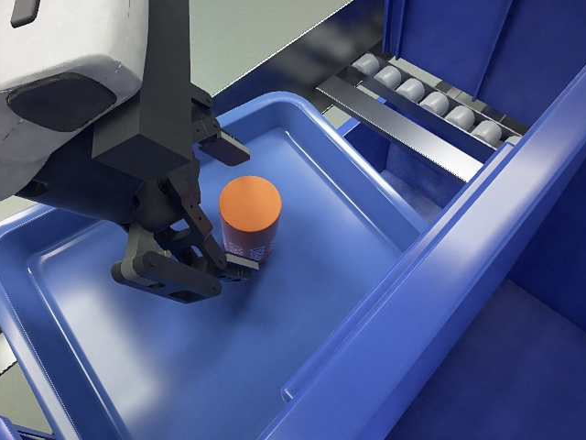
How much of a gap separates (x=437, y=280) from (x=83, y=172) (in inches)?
6.08

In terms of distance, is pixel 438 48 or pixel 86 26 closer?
pixel 86 26

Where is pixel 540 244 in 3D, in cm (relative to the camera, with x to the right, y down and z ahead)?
(18.6, 1.8, 31.4)

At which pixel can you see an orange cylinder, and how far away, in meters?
(239,214), 0.292 meters

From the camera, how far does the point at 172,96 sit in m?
0.166

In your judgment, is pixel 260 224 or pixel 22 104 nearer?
pixel 22 104

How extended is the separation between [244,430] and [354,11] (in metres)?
0.437

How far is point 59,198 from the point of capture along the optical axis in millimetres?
198

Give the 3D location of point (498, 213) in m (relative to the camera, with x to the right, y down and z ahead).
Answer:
(0.073, -0.002, 0.149)

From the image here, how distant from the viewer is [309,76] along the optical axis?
0.491 m

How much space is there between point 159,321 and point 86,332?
53 mm

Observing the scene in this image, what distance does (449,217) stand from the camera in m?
0.152

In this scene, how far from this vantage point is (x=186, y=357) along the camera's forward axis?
12.73 inches

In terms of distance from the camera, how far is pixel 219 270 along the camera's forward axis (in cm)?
27.0

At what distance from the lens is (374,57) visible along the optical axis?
52.3cm

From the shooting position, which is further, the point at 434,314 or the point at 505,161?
the point at 505,161

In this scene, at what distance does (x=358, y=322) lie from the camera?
0.134m

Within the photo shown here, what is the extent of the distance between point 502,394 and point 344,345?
25.0cm
